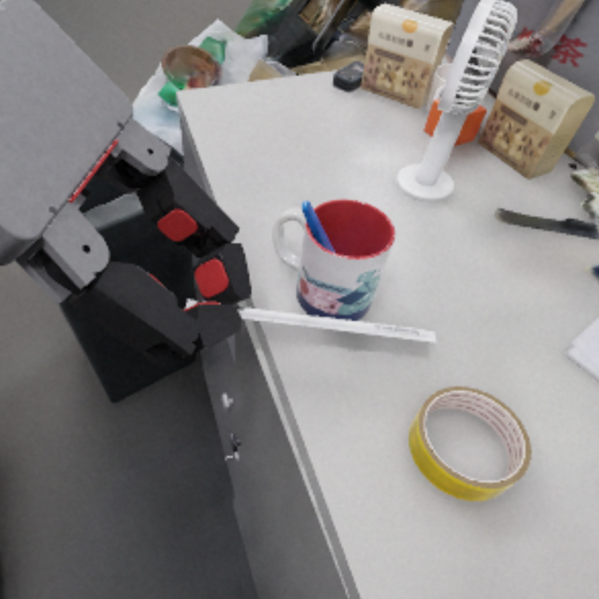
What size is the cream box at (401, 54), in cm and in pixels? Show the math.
Physical span: about 10.9 cm
Endpoints: (368, 43), (439, 67)
Apparent span = sqrt((439 - 368)^2 + (67 - 43)^2) = 75 px
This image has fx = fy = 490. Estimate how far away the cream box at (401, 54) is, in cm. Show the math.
Depth = focal length * physical span / apparent span = 490 * 10.9 / 75 = 71.2 cm
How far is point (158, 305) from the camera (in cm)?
35.8
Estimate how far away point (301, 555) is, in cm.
50.8
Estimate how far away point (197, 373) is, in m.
1.432
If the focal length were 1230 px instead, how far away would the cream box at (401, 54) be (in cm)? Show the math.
Depth = focal length * physical span / apparent span = 1230 * 10.9 / 75 = 178.8 cm
